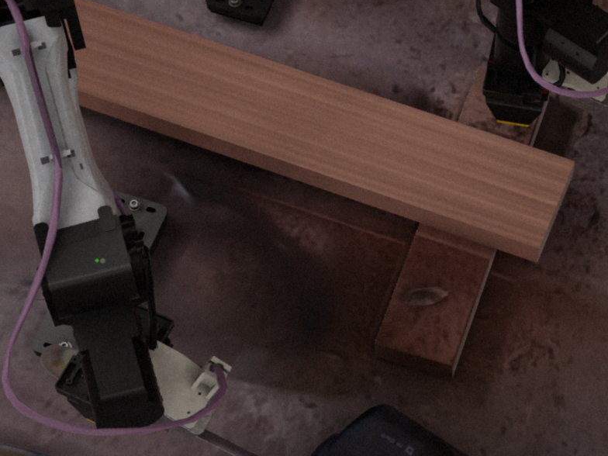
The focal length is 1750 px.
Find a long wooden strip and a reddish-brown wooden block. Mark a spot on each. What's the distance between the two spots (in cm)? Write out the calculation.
Long wooden strip: at (377, 157), depth ≈ 183.3 cm
Reddish-brown wooden block: at (444, 256), depth ≈ 180.8 cm
Difference in the image plane ≈ 12.4 cm
Depth difference = 183.3 − 180.8 = 2.5 cm
Distance = √(difference in the image plane² + depth difference²) = √(12.4² + 2.5²) = 12.6 cm
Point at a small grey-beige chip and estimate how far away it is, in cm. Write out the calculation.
Location: (426, 295)
Opposite edges: (402, 299), (447, 294)
Apparent span = √((447 − 402)² + (299 − 294)²) = 45 px
Actual span ≈ 4.6 cm
Distance from the camera = focal length × actual span / apparent span = 1750 × 4.6 / 45 = 178.9 cm
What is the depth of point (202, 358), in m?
1.782
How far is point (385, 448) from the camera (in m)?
1.667
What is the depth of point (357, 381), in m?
1.768
